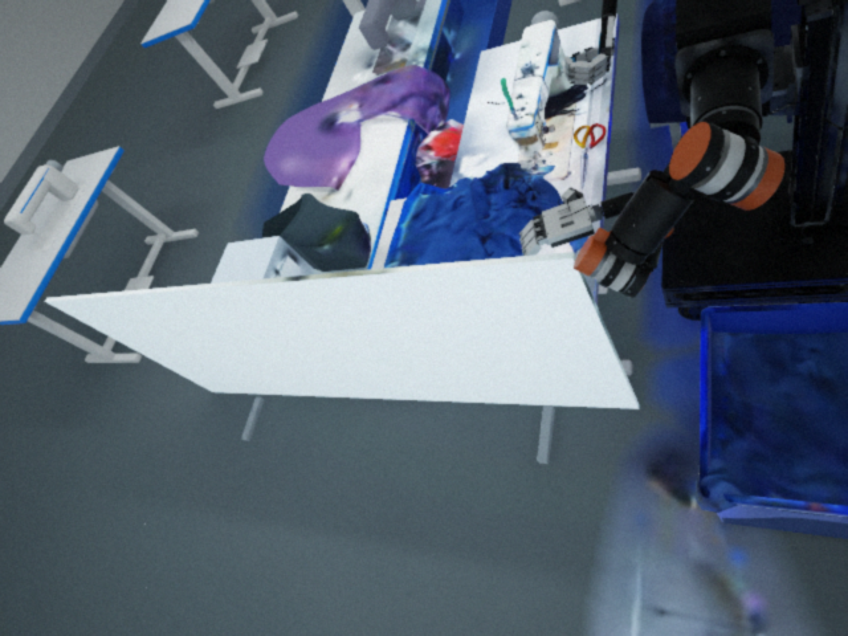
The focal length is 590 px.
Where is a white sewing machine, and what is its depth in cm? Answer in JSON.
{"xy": [524, 104], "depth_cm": 177.6}
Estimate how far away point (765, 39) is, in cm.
119.8
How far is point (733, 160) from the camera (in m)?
1.115
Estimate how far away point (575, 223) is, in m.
1.483
